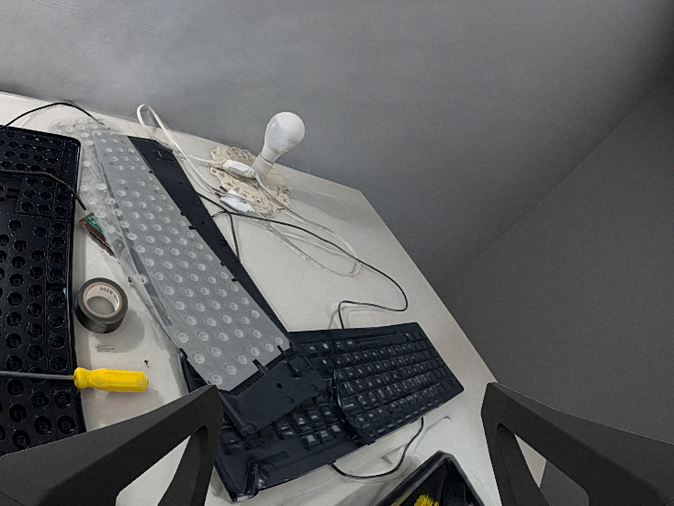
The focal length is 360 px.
Which is the more distant of the yellow screwdriver at [95, 379] and the translucent keyboard membrane at [221, 354]? Use a full sentence. -> Seen from the camera, of the yellow screwdriver at [95, 379] and the translucent keyboard membrane at [221, 354] the further one is the translucent keyboard membrane.
How far is point [188, 182] from where the picture was taken? Use a full sentence. -> The depth of point [188, 182] is 47.8 cm.
Distance of point [150, 495] from the lens? Use a full sentence. -> Point [150, 495] sits 19.9 cm from the camera.
The yellow screwdriver at [95, 379] to point [95, 398], how far? Use a full sentence. -> Measured in 3D, the distance from the yellow screwdriver at [95, 379] to point [95, 398] is 2.5 cm.
point [95, 398] vs point [150, 457], which is further away
Use a full sentence. -> Between point [150, 457] and point [95, 398], the one that lies farther from the camera is point [95, 398].
From this vantage point, how far off is point [320, 471]? Use a full sentence. -> Judging by eye, point [320, 471] is 31.1 cm from the camera.
